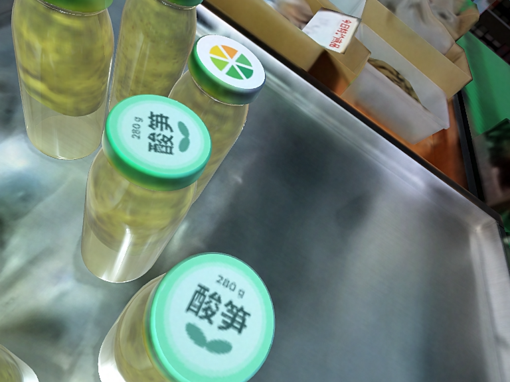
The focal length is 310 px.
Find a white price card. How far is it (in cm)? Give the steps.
Location: (334, 32)
Edge pixels: (312, 17), (352, 38)
Size in the image = sqrt((352 - 312)^2 + (38 - 17)^2) = 45 px
Real size: about 8.5 cm
Distance from the camera = focal length * real size / size in the image = 310 * 8.5 / 45 = 58.6 cm
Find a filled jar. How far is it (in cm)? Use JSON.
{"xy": [57, 119], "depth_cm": 24.4}
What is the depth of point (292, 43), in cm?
53.8
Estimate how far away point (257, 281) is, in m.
0.14
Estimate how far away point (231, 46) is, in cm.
21.7
